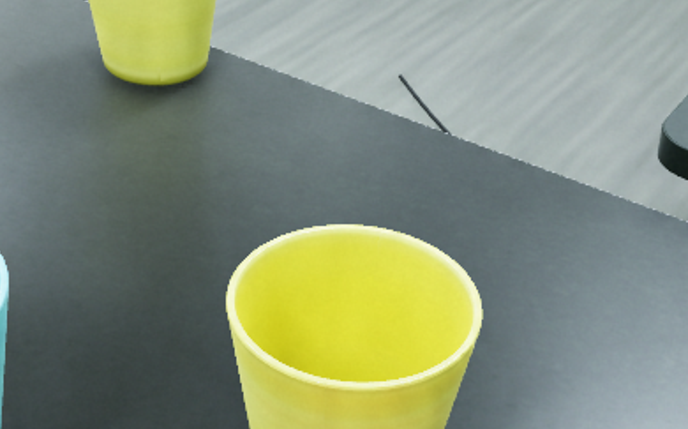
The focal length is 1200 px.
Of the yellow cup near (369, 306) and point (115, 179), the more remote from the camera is point (115, 179).
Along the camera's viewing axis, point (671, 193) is 191.3 cm out.
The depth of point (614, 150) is 200.8 cm.
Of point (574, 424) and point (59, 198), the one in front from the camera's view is point (574, 424).
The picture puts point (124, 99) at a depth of 61.7 cm.
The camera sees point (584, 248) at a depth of 53.8 cm.
